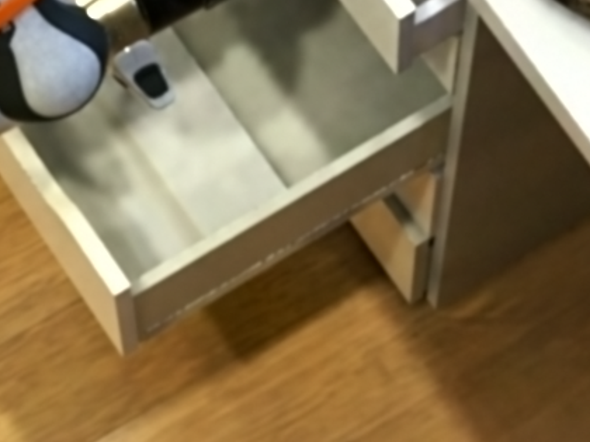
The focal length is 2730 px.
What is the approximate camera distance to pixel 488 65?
2259 mm

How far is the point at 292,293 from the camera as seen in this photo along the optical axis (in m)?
2.76

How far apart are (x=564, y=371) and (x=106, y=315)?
1.916 ft

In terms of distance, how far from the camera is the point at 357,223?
2.75m

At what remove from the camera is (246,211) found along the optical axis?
2408 millimetres

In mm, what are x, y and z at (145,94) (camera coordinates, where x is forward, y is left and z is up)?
(2191, 120, 101)

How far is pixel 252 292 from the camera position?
2760mm

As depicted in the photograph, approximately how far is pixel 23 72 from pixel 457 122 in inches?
19.08

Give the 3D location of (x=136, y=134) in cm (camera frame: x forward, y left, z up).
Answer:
(243.7, 14.1, 7.8)

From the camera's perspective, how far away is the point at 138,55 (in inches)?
85.46

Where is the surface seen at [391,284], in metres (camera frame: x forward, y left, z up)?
(2.766, -0.098, -0.064)

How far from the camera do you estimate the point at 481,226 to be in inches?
102.58

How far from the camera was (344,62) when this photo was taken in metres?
2.49

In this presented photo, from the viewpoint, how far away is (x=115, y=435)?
8.855 feet
